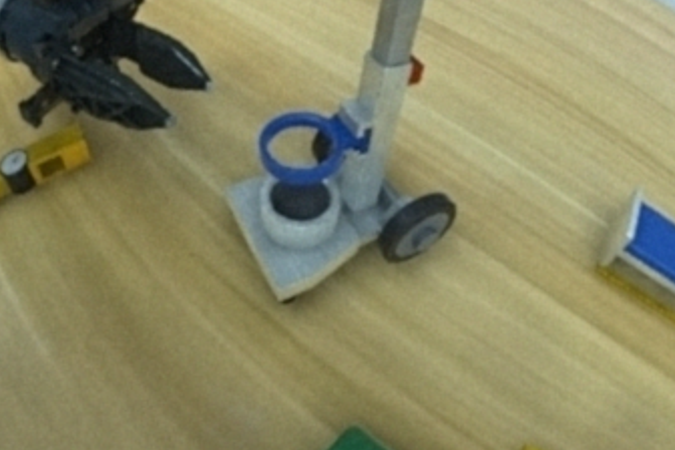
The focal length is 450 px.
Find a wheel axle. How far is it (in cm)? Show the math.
Location: (408, 228)
Edges: (384, 258), (447, 194)
Size in pixels = sqrt((447 - 384)^2 + (258 - 194)^2) = 90 px
True size: about 4.6 cm
Distance from the camera = focal length * true size / size in pixels = 450 * 4.6 / 90 = 23.0 cm
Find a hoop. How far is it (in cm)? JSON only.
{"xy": [278, 125], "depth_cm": 19.8}
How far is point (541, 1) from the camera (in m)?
0.568
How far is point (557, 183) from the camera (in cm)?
32.1
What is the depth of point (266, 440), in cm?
17.5
